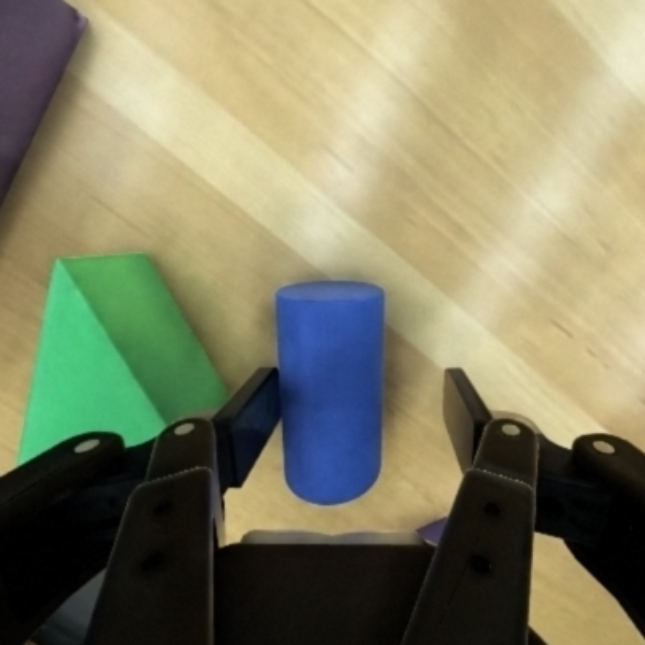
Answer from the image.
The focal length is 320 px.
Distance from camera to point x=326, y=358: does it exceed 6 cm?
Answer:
yes
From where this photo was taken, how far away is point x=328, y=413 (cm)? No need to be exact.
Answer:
It's 11 cm away.
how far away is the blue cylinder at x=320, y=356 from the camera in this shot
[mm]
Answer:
Depth: 102 mm.
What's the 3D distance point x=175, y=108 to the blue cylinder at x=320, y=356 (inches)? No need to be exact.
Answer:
Best guess: 4 in.
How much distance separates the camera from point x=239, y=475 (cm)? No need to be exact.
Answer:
Looks like 10 cm.
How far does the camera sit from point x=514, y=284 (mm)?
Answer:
Point x=514, y=284 sits about 120 mm away.
